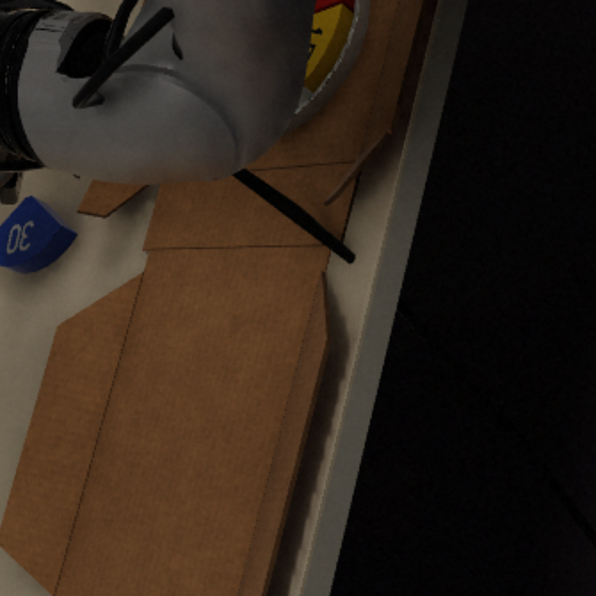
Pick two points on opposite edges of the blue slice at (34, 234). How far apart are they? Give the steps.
Real size ~ 5.3 cm
Opposite edges: (3, 266), (56, 213)
Apparent size = sqrt((56 - 3)**2 + (266 - 213)**2) = 75 px
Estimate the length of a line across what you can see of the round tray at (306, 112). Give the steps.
Real size ~ 7.3 cm
Opposite edges: (298, 126), (369, 9)
Apparent size = sqrt((369 - 298)**2 + (126 - 9)**2) = 137 px
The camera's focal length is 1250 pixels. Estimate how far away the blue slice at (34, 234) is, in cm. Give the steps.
Distance = focal length * real size / apparent size = 1250 * 5.3 / 75 = 88.3 cm
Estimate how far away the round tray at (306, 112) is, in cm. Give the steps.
Distance = focal length * real size / apparent size = 1250 * 7.3 / 137 = 66.6 cm
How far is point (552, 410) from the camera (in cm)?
141.5
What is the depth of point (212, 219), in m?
0.72
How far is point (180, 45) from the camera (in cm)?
46.1
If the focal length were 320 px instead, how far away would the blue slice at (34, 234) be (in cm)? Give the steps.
Distance = focal length * real size / apparent size = 320 * 5.3 / 75 = 22.6 cm
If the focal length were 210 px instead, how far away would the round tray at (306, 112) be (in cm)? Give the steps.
Distance = focal length * real size / apparent size = 210 * 7.3 / 137 = 11.2 cm
